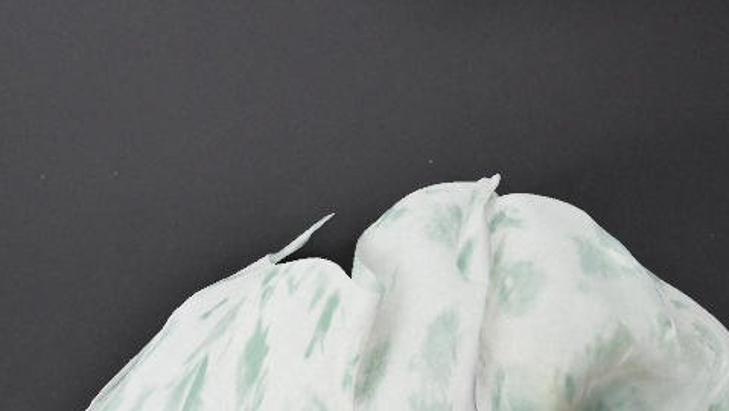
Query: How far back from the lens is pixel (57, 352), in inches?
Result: Its depth is about 10.3 inches.
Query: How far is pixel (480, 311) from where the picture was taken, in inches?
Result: It's roughly 6.1 inches from the lens.
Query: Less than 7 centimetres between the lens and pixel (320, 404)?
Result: no
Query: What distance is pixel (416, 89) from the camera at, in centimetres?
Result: 29.0 centimetres, roughly.
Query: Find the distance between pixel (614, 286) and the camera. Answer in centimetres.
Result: That's 16.6 centimetres.
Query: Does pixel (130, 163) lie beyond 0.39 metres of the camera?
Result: no
